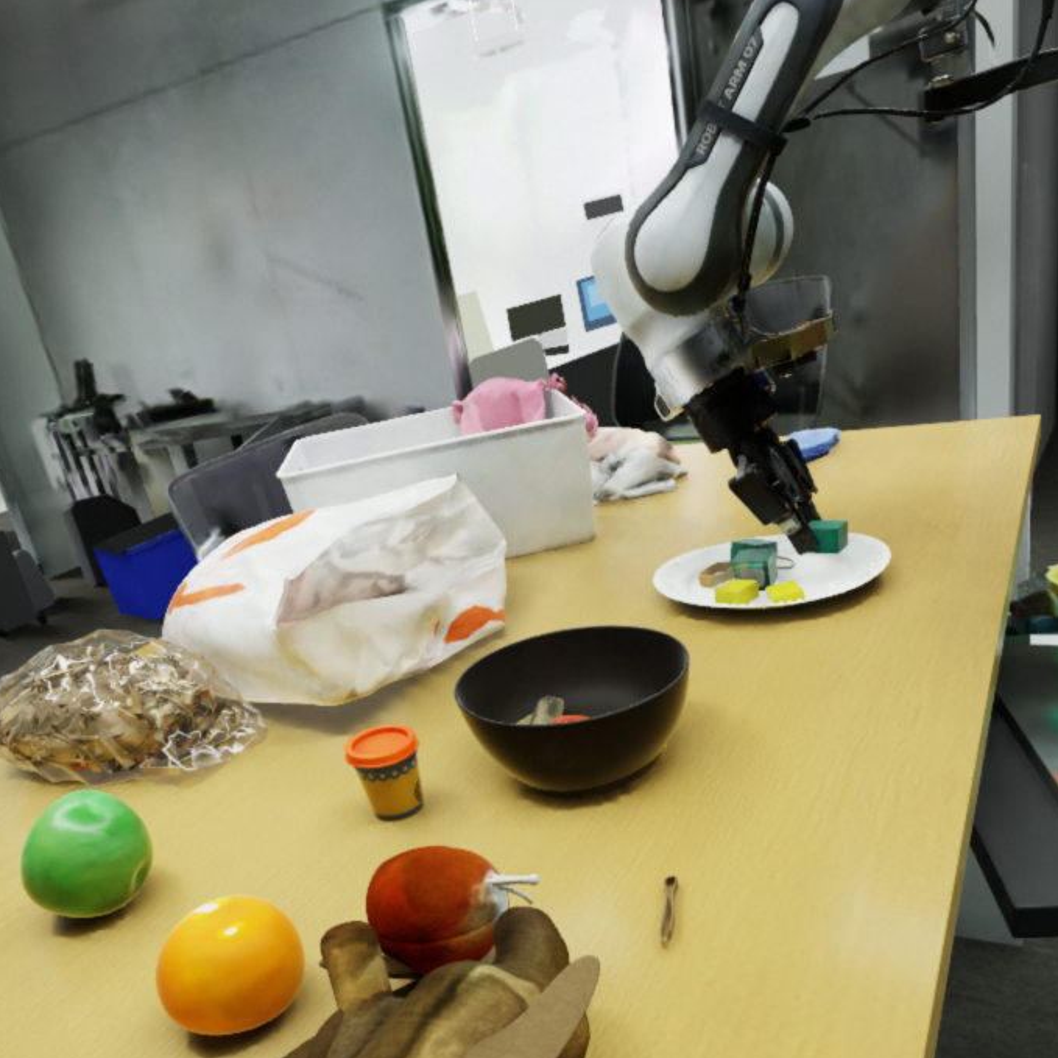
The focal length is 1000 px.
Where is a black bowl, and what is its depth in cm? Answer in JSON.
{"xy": [639, 725], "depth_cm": 64.8}
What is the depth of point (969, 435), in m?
1.378
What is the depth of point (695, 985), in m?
0.495
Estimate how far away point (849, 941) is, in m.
0.502
